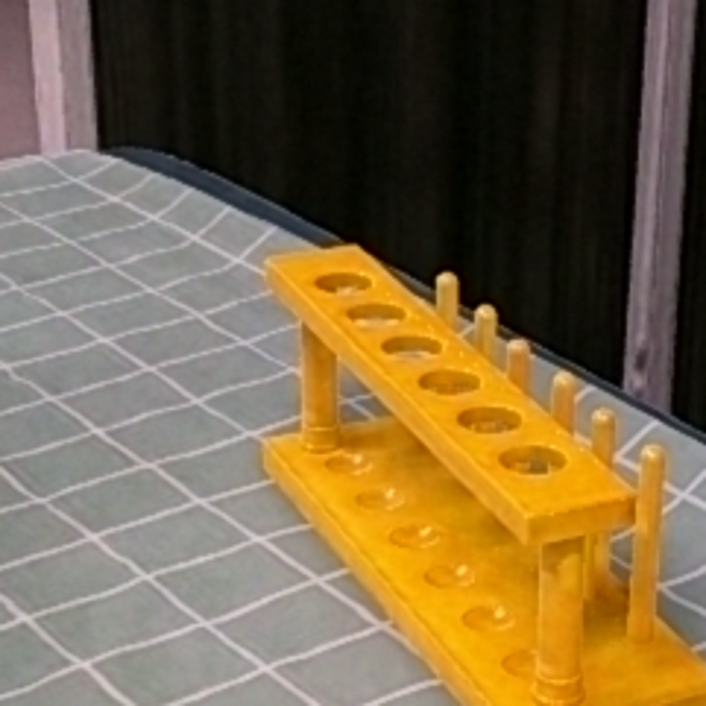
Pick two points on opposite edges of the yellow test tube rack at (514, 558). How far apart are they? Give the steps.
True span ≈ 9.5 cm
Edges: (366, 591), (573, 418)
Span in pixels = √((573 − 366)² + (591 − 418)²) = 270 px
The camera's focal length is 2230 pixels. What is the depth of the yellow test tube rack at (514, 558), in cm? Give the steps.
Depth = focal length × true span ÷ span in pixels = 2230 × 9.5 ÷ 270 = 78.5 cm
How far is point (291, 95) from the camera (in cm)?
138.5
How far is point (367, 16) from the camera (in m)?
1.387
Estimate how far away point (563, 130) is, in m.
1.492
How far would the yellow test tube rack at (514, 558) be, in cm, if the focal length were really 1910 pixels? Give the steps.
Depth = focal length × true span ÷ span in pixels = 1910 × 9.5 ÷ 270 = 67.2 cm
